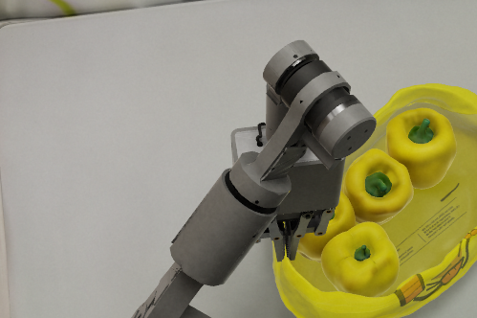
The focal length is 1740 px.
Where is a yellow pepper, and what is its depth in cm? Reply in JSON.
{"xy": [418, 148], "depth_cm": 177.5}
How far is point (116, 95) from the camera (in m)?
1.90
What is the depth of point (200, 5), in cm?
195.0
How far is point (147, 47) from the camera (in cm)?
192.7
